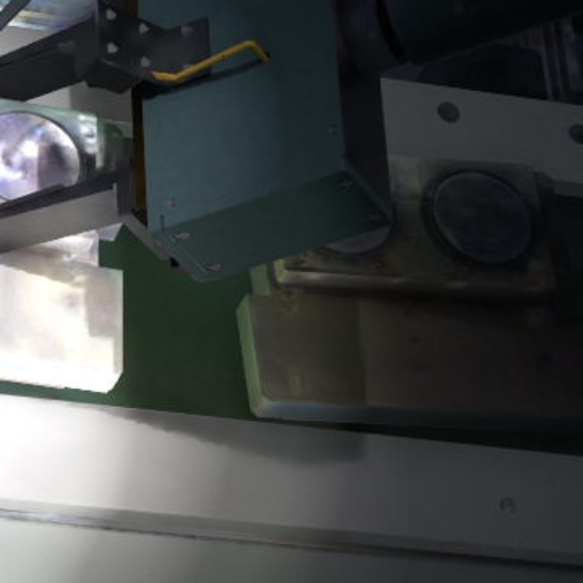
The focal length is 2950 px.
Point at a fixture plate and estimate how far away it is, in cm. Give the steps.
Pixel: (329, 342)
Opposite edges: (252, 282), (555, 297)
Apparent size = √((555 − 252)² + (297 − 282)²) = 303 px
Real size ≈ 13.5 cm
Distance from the camera = focal length × real size ÷ apparent size = 2950 × 13.5 ÷ 303 = 131.4 cm
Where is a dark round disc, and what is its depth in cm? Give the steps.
Pixel: (460, 203)
Opposite edges: (435, 194), (529, 241)
Apparent size = √((529 − 435)² + (241 − 194)²) = 105 px
Real size ≈ 4.5 cm
Distance from the camera = focal length × real size ÷ apparent size = 2950 × 4.5 ÷ 105 = 126.4 cm
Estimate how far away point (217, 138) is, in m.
1.12
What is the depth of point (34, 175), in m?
1.21
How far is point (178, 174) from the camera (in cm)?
112.3
